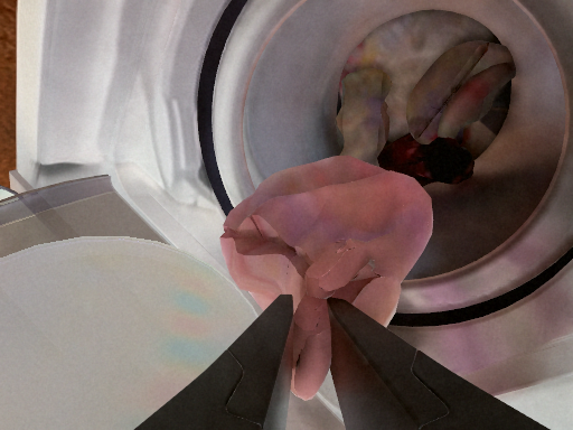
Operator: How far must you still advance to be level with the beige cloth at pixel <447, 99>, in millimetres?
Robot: about 262 millimeters
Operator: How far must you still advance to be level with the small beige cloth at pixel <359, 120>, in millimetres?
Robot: about 287 millimeters
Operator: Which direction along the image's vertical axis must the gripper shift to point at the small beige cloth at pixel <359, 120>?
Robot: up
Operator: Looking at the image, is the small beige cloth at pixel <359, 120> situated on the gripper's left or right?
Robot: right
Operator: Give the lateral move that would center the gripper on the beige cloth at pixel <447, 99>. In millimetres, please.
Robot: right 165 millimeters
